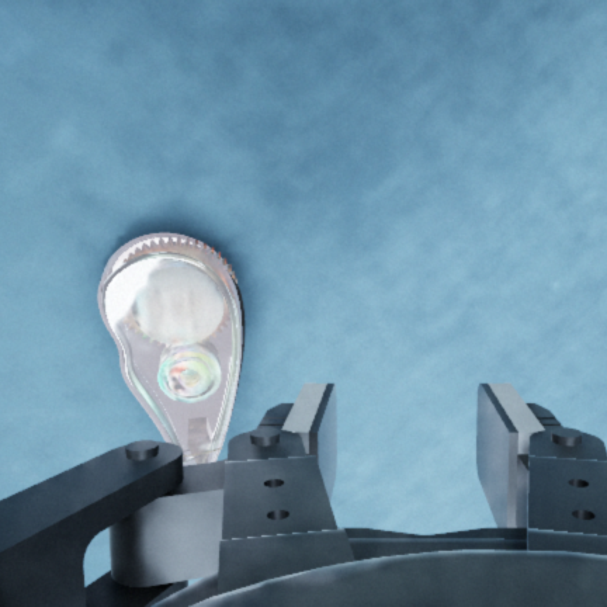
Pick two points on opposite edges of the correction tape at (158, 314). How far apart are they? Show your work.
True span ≈ 3.9 cm
Opposite edges: (121, 369), (244, 325)
Apparent span = √((244 - 121)² + (369 - 325)²) = 131 px
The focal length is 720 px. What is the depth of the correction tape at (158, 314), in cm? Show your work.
Depth = focal length · true span / apparent span = 720 · 3.9 / 131 = 21.4 cm
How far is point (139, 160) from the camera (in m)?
0.204
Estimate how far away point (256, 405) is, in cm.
25.2
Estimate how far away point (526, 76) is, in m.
0.214
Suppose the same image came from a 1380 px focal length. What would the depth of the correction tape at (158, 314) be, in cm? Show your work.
Depth = focal length · true span / apparent span = 1380 · 3.9 / 131 = 41.1 cm
